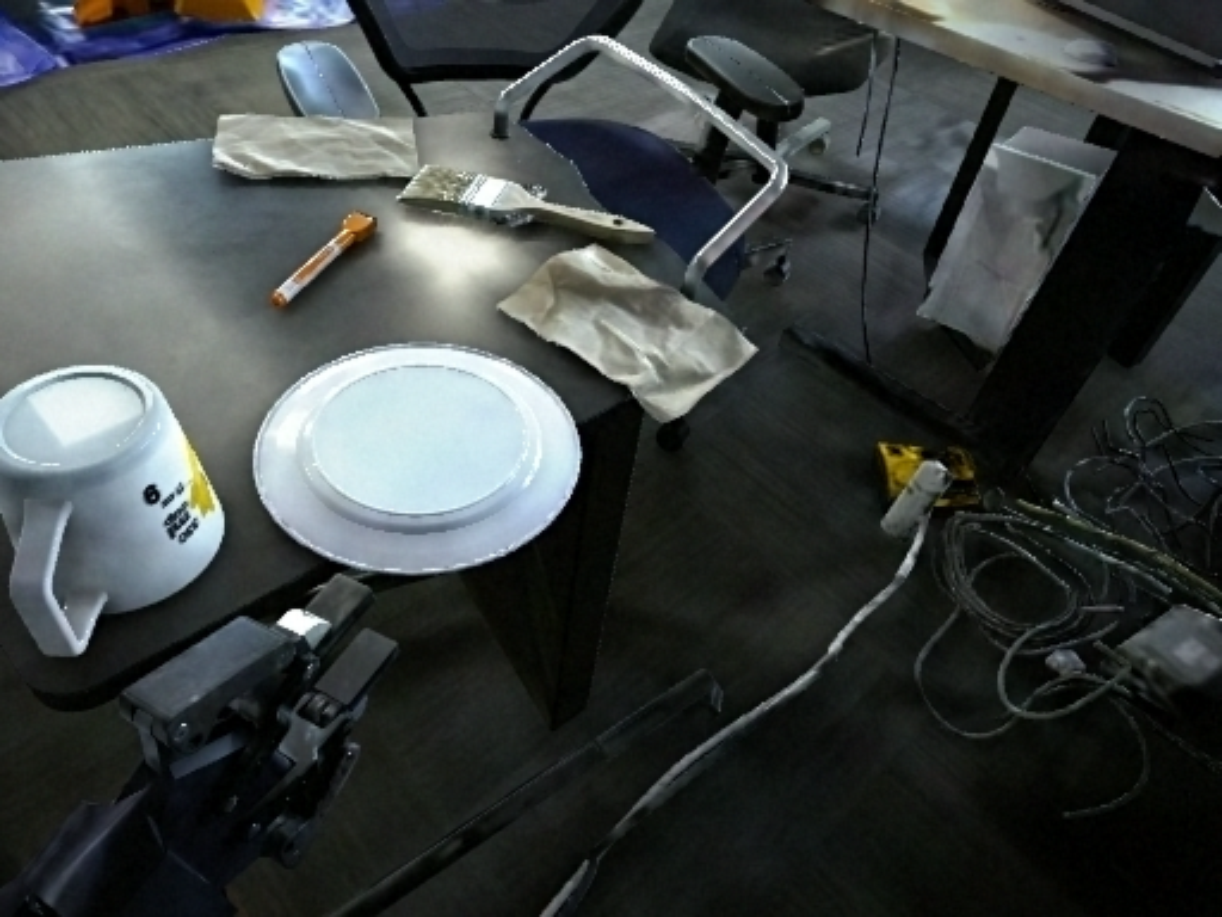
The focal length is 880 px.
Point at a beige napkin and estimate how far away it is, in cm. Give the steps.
Location: (356, 154)
Endpoints: (213, 146), (414, 146)
Span in pixels = 414 - 213 = 201 px
Real span ≈ 16.4 cm
Depth = focal length × real span / span in pixels = 880 × 16.4 / 201 = 71.8 cm
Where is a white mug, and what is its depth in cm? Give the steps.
Location: (89, 459)
Endpoints: (29, 379), (142, 606)
Span in pixels = √((142 - 29)² + (606 - 379)²) = 254 px
Real span ≈ 11.8 cm
Depth = focal length × real span / span in pixels = 880 × 11.8 / 254 = 40.9 cm
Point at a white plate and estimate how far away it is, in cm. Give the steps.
Location: (404, 462)
Endpoints: (252, 459), (579, 459)
Span in pixels = 579 - 252 = 327 px
Real span ≈ 18.9 cm
Depth = focal length × real span / span in pixels = 880 × 18.9 / 327 = 50.9 cm
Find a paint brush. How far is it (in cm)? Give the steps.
Location: (457, 192)
Endpoints: (408, 183), (653, 230)
Span in pixels = √((653 - 408)² + (230 - 183)²) = 249 px
Real span ≈ 20.3 cm
Depth = focal length × real span / span in pixels = 880 × 20.3 / 249 = 71.7 cm
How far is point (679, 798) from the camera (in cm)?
111.9
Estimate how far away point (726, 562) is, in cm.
139.2
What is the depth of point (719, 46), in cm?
125.0
